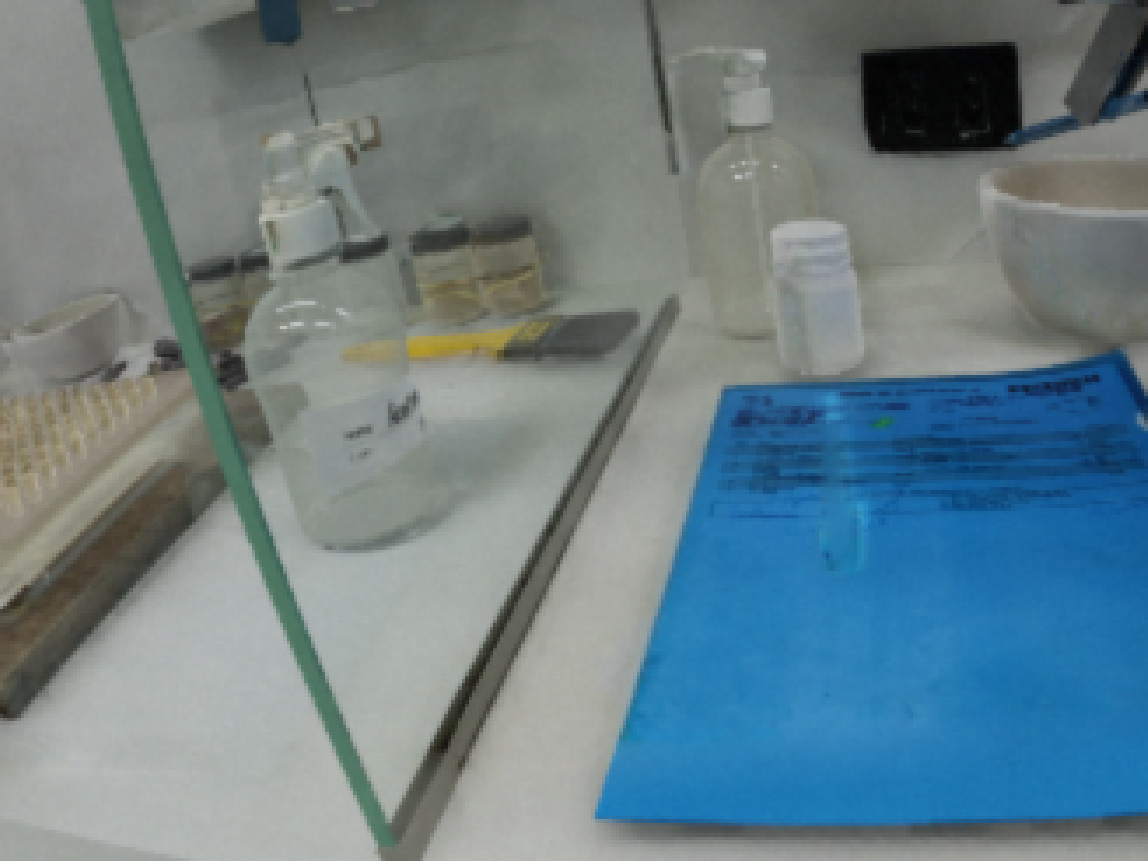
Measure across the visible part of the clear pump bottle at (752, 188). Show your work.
Real span ≈ 7.7 cm
Edge pixels: (696, 199), (815, 176)
Span in pixels = √((815 - 696)² + (199 - 176)²) = 121 px
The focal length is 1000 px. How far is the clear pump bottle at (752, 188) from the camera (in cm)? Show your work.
Distance from the camera = focal length · real span / span in pixels = 1000 · 7.7 / 121 = 63.6 cm
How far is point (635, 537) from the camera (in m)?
0.450
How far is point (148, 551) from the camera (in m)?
0.499
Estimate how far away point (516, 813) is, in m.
0.312
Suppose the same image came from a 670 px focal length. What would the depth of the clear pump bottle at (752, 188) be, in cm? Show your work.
Distance from the camera = focal length · real span / span in pixels = 670 · 7.7 / 121 = 42.6 cm
